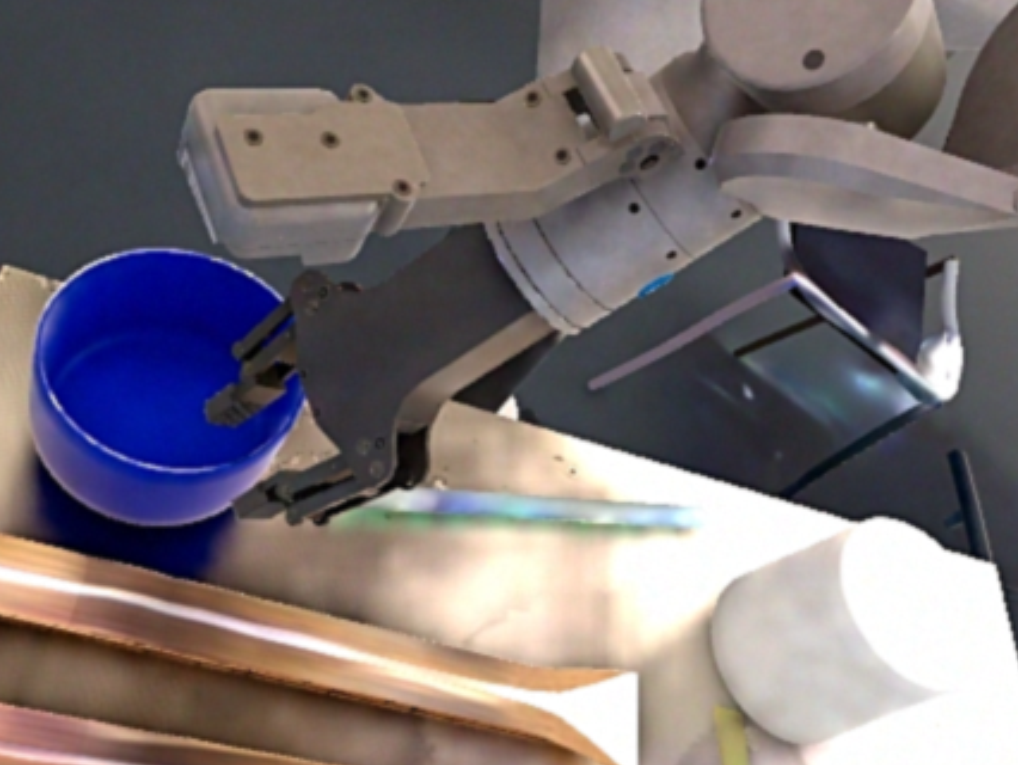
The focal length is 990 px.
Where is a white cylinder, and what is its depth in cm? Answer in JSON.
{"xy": [906, 634], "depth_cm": 47.9}
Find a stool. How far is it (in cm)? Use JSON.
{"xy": [837, 273], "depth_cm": 140.1}
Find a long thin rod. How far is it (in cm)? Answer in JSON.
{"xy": [687, 515], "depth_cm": 58.0}
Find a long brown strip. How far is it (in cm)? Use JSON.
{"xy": [278, 656], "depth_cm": 43.8}
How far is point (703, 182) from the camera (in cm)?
29.2
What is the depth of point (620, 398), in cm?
183.8
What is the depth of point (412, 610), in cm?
49.2
